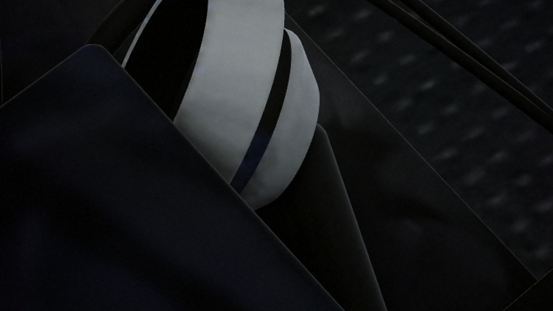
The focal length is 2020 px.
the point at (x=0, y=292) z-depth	51.3 centimeters
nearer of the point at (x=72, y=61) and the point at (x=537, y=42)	The point at (x=72, y=61)
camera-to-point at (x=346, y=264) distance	60.9 centimeters
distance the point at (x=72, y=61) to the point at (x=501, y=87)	20.9 centimeters
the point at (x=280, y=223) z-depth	60.2 centimeters
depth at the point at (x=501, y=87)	70.1 centimeters
